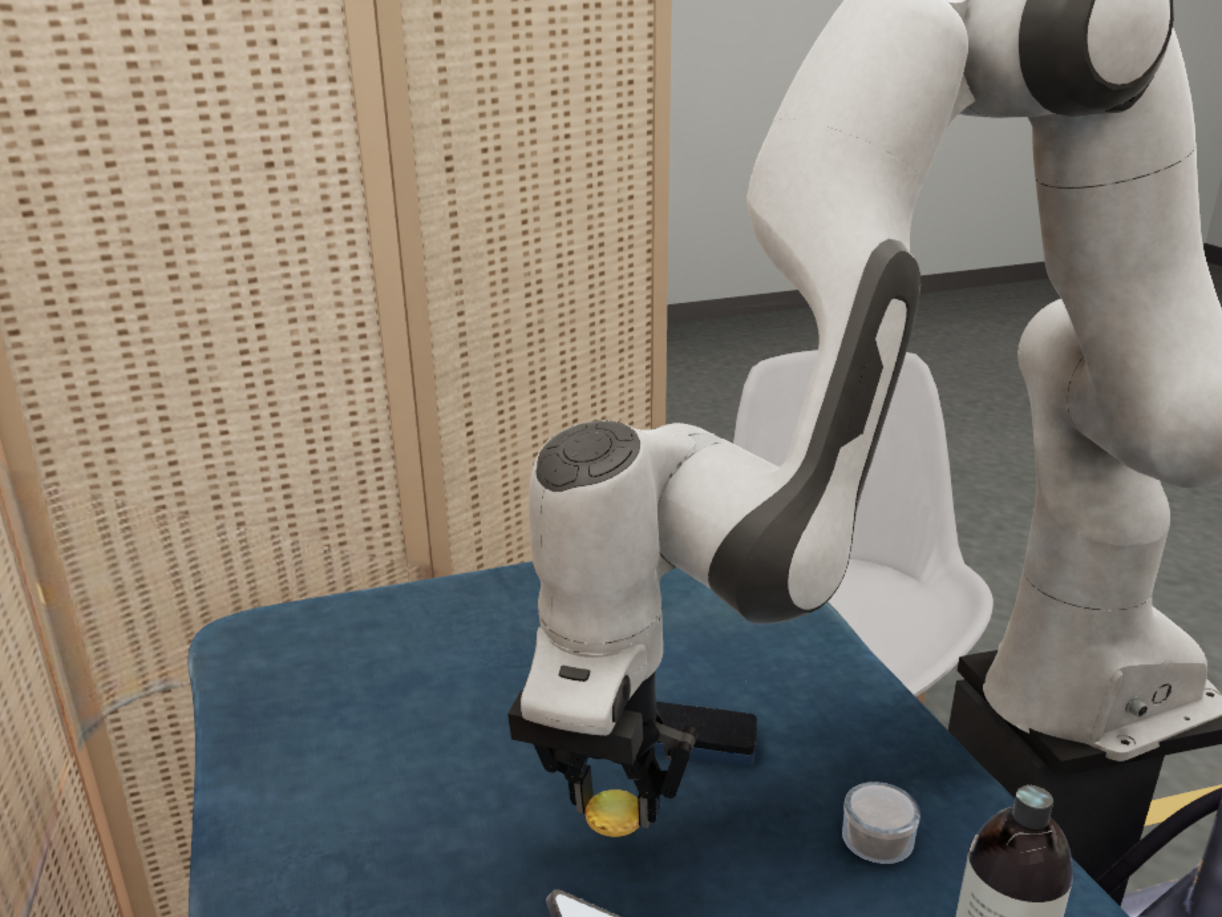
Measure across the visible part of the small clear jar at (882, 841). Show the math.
True size ≈ 5.8 cm
Edge pixels: (842, 834), (913, 848)
Apparent size = sqrt((913 - 842)^2 + (848 - 834)^2) = 72 px
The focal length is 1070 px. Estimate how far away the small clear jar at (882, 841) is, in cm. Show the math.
Distance from the camera = focal length * true size / apparent size = 1070 * 5.8 / 72 = 86.2 cm
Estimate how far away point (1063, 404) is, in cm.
92.2
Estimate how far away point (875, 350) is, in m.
0.675
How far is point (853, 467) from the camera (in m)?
0.688
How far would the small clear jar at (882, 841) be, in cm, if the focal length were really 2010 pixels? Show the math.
Distance from the camera = focal length * true size / apparent size = 2010 * 5.8 / 72 = 161.9 cm
